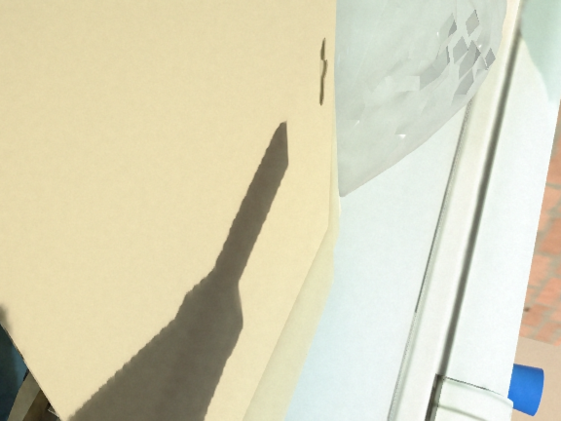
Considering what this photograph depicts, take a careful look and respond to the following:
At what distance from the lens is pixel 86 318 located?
0.346 ft

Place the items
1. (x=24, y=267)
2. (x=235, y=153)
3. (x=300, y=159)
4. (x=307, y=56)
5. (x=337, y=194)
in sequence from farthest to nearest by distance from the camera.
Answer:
(x=337, y=194) > (x=300, y=159) > (x=307, y=56) > (x=235, y=153) > (x=24, y=267)

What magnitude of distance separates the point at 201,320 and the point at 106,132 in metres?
0.073

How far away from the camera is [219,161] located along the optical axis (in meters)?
0.145

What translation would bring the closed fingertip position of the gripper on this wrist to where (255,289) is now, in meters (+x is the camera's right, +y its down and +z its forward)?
(-0.012, 0.017, 0.096)

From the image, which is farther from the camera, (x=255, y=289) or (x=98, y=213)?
(x=255, y=289)

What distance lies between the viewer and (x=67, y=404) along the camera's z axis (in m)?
0.106

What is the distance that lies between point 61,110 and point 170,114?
0.032 m

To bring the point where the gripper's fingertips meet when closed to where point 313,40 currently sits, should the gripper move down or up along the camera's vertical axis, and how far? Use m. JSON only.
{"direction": "up", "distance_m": 0.066}

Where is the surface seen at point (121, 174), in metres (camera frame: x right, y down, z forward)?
(-0.028, -0.006, 0.105)

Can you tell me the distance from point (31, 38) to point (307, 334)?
0.856 ft

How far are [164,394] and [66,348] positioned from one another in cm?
5.0

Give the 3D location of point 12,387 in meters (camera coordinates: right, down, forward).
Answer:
(-0.044, 0.029, 0.098)

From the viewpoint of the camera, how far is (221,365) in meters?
0.183

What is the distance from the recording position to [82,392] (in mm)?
110

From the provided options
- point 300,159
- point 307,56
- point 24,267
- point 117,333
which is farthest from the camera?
point 300,159

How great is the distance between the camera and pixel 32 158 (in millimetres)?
83

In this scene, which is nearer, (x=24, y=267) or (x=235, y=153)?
(x=24, y=267)

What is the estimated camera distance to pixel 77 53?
3.43 inches

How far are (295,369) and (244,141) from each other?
18.4 centimetres

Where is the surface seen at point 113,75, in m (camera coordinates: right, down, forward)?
(-0.027, -0.022, 0.096)

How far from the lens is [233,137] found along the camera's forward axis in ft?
0.491

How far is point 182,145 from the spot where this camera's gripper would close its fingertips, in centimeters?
4.0

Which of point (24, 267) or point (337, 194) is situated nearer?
point (24, 267)

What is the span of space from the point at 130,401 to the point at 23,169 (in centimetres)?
6.7

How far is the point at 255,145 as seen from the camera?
0.167m

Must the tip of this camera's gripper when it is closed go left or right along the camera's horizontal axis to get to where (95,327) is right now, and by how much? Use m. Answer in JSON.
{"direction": "left", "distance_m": 0.038}
